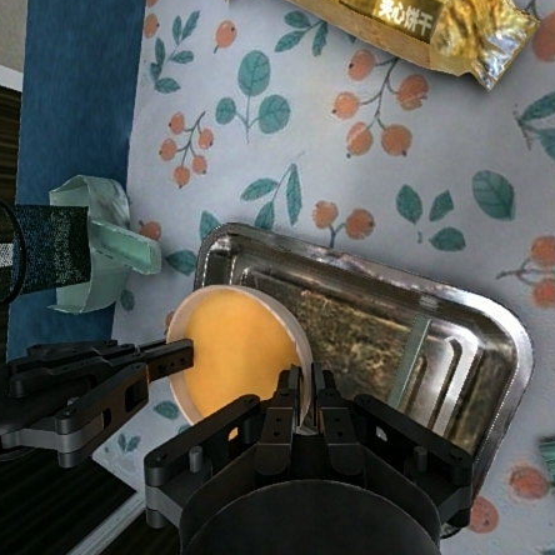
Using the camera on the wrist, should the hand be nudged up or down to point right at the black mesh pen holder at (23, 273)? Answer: up
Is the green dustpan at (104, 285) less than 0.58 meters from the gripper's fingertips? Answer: yes
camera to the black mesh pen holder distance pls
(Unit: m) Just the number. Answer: 0.253
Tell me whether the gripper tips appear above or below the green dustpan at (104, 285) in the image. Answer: below
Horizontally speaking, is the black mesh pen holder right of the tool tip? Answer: no
